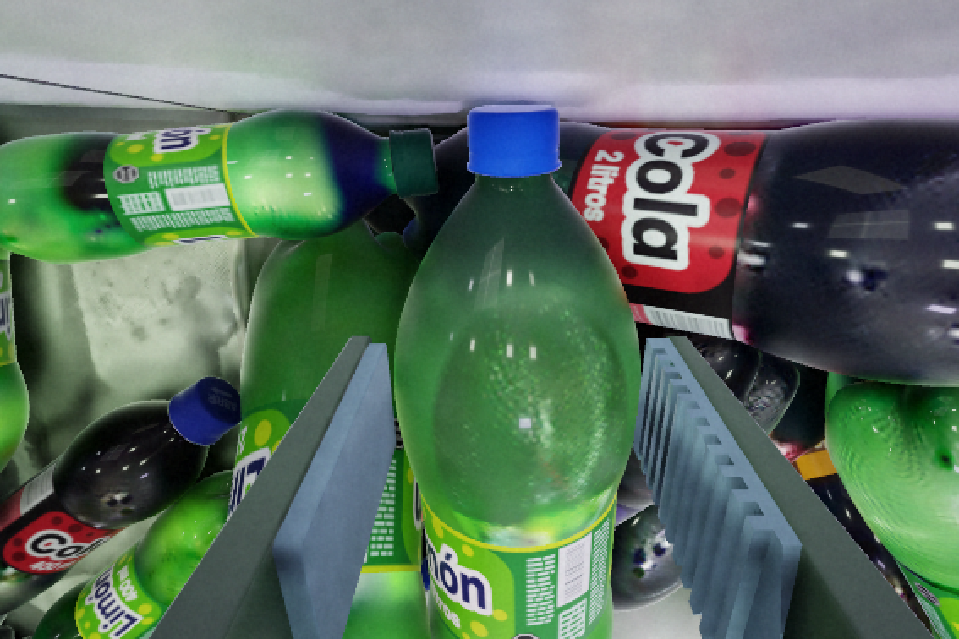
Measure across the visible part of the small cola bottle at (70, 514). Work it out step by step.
True size: about 5.0 cm
Endpoints: (41, 470), (94, 549)
Apparent size = sqrt((94 - 41)^2 + (549 - 470)^2) = 95 px
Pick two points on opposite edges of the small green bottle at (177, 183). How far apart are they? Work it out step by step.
True size: about 5.0 cm
Endpoints: (172, 128), (184, 244)
Apparent size = sqrt((184 - 172)^2 + (244 - 128)^2) = 117 px
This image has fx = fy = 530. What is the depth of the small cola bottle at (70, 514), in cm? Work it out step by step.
Depth = focal length * true size / apparent size = 530 * 5.0 / 95 = 27.9 cm
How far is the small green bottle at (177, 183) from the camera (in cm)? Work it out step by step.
Depth = focal length * true size / apparent size = 530 * 5.0 / 117 = 22.6 cm
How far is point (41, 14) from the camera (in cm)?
7.2
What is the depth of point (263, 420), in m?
0.24
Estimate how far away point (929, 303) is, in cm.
16.2
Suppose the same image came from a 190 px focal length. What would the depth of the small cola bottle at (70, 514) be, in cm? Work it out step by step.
Depth = focal length * true size / apparent size = 190 * 5.0 / 95 = 10.0 cm
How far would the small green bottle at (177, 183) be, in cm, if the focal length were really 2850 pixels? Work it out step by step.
Depth = focal length * true size / apparent size = 2850 * 5.0 / 117 = 121.8 cm
